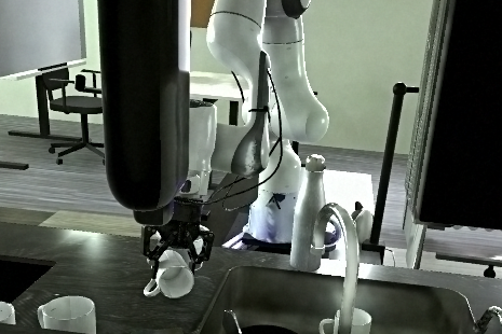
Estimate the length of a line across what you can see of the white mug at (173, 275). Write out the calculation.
True size ≈ 8.2 cm
Edges: (164, 296), (182, 258)
Size in pixels = √((182 - 164)² + (296 - 258)²) = 42 px
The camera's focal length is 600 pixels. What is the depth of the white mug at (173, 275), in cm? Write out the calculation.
Distance = focal length · true size / size in pixels = 600 · 8.2 / 42 = 117.1 cm
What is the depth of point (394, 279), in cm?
134.7
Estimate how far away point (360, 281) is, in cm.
134.1
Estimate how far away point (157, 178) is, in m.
0.733
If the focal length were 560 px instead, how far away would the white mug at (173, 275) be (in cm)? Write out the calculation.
Distance = focal length · true size / size in pixels = 560 · 8.2 / 42 = 109.3 cm
